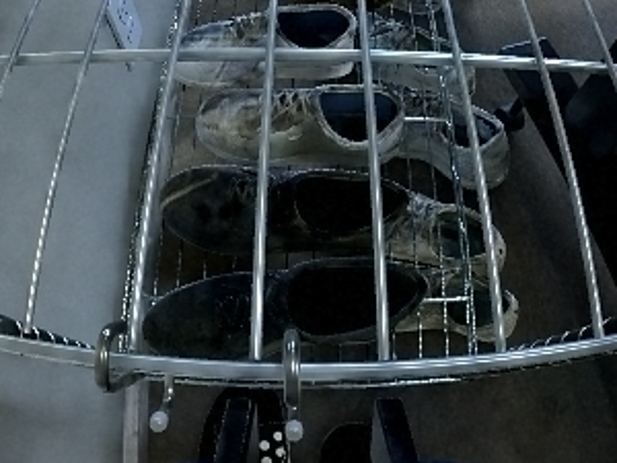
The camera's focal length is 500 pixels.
Estimate the camera's range to the metal hook @ 295,344.
About 114 mm
What's the length of the vector from the metal hook @ 295,344 to the point at 151,85?
About 666 mm
Out of the point at 142,394 and the point at 342,307, which one is the farther away?
The point at 142,394
Given 900 mm, is the point at 342,414 nearer the camera than that? Answer yes or no.
Yes
Please report the distance between the lens and the point at 605,227.
About 544 mm
Along the viewing direction, how far away is the point at 81,25?
About 430 mm
For this image, is the point at 151,85 less than 1700 mm away from the camera? Answer yes or no.
Yes
what depth is the point at 286,223 at
About 489 mm
